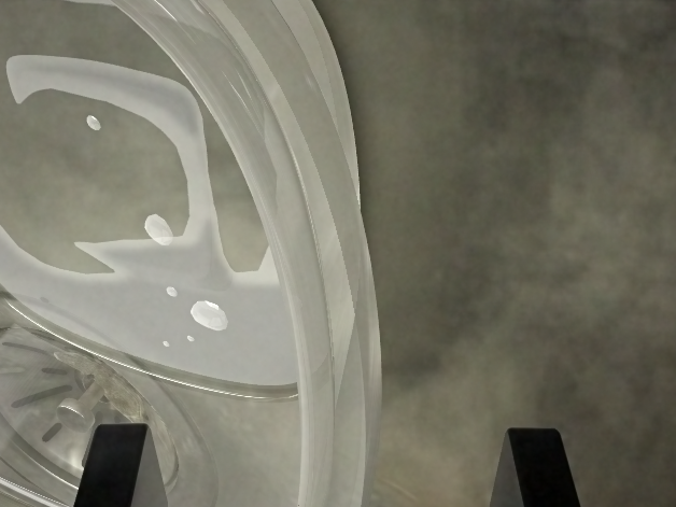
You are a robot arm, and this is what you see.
Please report the distance between the lens and point (490, 267). ~164 mm
Can you tell how far point (481, 160) is from the camera? ~150 mm
Determine the distance from point (412, 111) to point (377, 37). ~16 mm
How far back from the lens is point (498, 58)? ~137 mm
What depth does the camera see point (629, 121) at? ~135 mm
What's the distance from my viewpoint to point (377, 37)? ~143 mm
Would point (469, 351) be more than 400 mm from the camera in this shot? Write 1 for yes and 0 for no. 0
